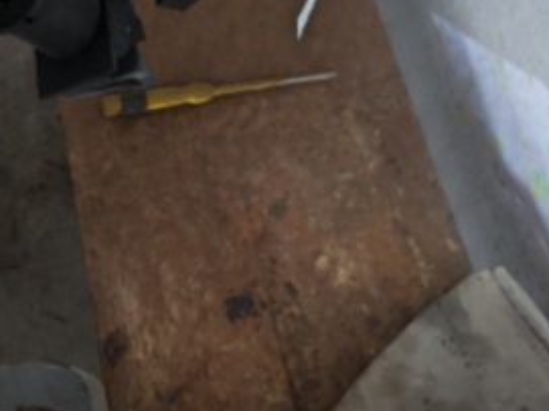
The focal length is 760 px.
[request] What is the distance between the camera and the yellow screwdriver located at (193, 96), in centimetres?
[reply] 67.8
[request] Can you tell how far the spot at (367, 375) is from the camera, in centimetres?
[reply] 64.9
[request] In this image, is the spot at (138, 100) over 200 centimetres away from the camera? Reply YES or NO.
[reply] NO.
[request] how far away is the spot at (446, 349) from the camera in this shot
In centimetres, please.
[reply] 66.0
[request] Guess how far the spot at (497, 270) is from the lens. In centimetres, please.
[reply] 67.5
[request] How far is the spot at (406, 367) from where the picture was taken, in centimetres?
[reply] 65.3
